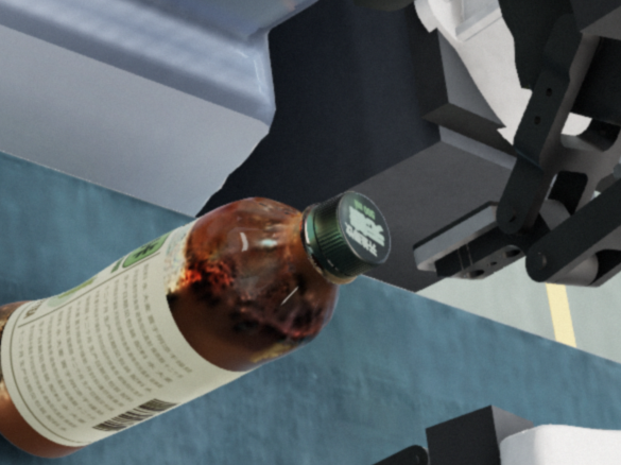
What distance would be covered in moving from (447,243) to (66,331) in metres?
0.280

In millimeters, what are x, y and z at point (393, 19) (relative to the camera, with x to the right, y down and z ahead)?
(47, -120, 1437)

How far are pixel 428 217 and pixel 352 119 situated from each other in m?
0.078

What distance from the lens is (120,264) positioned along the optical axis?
1.010 meters

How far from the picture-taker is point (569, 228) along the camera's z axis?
735 mm

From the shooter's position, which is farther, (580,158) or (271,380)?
(271,380)

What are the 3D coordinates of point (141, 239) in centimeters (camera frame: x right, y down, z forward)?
(-7.7, 0.3, 116.8)

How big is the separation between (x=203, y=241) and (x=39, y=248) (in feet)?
0.533

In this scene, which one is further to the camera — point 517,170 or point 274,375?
point 274,375

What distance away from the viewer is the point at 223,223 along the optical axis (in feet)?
3.189

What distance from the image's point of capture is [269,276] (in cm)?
96.0

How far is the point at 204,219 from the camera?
984mm

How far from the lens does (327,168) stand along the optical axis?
4.740 ft

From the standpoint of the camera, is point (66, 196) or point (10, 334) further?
point (66, 196)

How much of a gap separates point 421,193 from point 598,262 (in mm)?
694

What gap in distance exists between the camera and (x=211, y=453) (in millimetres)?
1147

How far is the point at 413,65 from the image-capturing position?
139.6cm

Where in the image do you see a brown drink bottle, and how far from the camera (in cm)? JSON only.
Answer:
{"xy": [73, 347], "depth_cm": 100.9}
